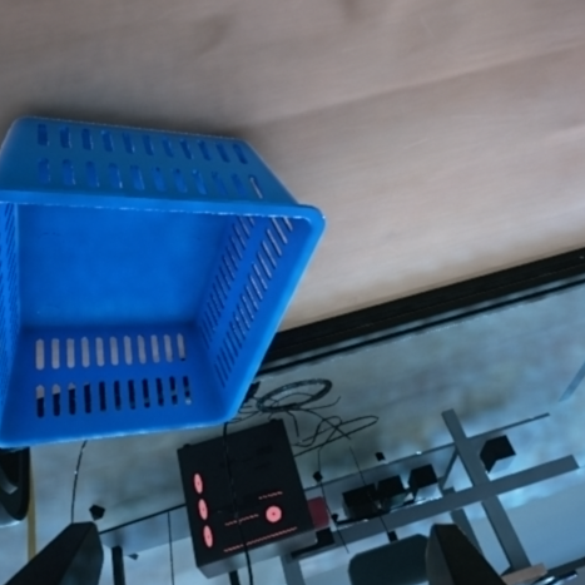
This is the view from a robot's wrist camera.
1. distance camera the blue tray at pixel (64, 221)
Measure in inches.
9.7 inches
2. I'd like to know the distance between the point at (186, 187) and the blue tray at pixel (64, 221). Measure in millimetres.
80 millimetres
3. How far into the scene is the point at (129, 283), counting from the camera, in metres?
0.287 metres
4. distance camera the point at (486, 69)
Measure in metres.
0.247 metres
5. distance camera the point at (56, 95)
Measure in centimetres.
20.5 centimetres
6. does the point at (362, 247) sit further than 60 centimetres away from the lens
no
